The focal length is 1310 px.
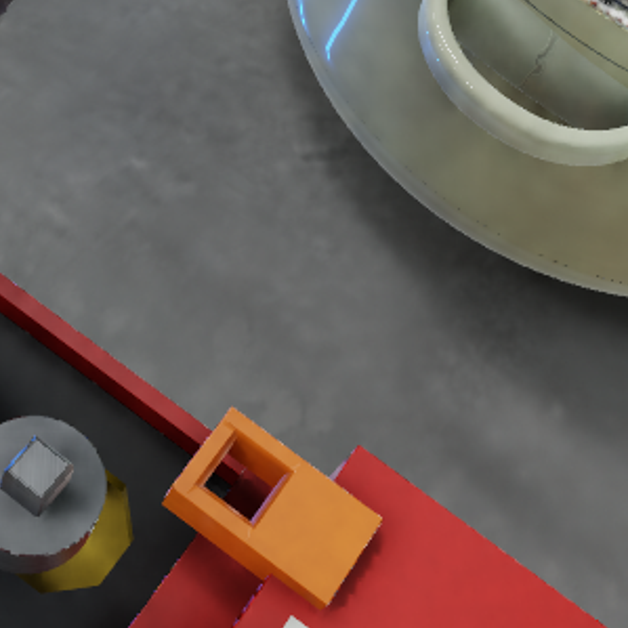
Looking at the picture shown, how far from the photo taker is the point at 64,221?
0.409 metres

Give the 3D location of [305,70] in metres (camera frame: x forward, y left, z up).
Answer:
(0.454, 0.003, 0.085)

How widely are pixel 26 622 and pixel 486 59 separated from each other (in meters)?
0.187

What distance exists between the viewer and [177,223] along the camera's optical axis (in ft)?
1.372

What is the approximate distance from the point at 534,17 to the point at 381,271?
4.71 inches

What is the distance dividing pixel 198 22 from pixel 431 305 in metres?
0.128

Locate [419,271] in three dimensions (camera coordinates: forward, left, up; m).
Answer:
(0.433, -0.034, 0.014)

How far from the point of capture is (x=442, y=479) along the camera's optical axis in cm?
40.6

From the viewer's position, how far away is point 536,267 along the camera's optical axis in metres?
0.414

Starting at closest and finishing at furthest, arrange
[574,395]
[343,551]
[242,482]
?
[343,551], [242,482], [574,395]

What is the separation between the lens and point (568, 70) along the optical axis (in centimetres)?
33.8

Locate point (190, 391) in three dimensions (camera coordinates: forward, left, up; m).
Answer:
(0.397, 0.037, -0.023)

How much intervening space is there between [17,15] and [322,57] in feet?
0.351

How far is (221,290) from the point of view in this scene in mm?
413

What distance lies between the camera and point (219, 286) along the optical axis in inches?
16.27

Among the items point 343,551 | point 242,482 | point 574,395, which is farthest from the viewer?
point 574,395

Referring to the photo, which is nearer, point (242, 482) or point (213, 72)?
point (242, 482)

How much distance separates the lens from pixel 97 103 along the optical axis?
1.405 feet

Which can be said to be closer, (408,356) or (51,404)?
(51,404)

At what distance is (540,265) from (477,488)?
2.81 inches

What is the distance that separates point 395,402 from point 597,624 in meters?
0.161

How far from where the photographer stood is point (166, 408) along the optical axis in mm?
277

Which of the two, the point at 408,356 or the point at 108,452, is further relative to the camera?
the point at 408,356
